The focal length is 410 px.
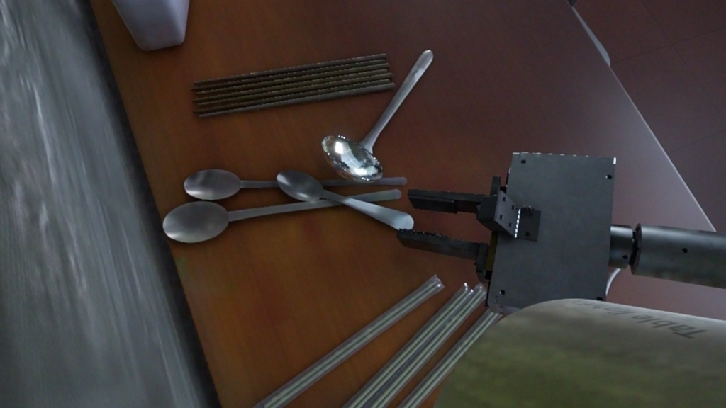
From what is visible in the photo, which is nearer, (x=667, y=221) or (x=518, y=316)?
(x=518, y=316)

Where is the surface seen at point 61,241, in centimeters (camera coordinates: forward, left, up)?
(22.5, 16.4, -2.0)

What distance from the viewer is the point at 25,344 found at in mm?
163

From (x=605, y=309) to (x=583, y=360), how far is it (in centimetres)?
5.7

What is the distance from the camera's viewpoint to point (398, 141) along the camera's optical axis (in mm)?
474

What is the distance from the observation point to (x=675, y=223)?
1.653 ft

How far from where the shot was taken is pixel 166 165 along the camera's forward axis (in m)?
0.420

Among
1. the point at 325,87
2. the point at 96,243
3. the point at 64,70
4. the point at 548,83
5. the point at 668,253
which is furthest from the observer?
the point at 548,83

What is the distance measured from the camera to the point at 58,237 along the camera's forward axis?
22.3cm

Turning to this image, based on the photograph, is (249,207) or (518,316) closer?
(518,316)

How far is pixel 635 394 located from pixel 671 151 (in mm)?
1744

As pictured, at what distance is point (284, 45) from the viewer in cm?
48.7

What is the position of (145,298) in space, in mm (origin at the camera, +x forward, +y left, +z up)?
(336, 177, -77)

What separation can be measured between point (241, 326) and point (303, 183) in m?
0.152

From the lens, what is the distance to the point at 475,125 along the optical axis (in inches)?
19.61

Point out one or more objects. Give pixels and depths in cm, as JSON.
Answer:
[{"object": "long steel spoon", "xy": [198, 218], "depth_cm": 40.7}, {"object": "wrapped chopsticks", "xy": [320, 370], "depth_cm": 38.1}, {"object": "silver metal spoon", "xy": [394, 219], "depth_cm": 43.9}, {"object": "chopstick", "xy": [364, 68], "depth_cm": 48.9}, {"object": "silver perforated steel ladle", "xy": [360, 166], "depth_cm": 45.2}]

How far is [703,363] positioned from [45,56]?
1.385ft

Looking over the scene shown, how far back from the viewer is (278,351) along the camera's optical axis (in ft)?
1.261
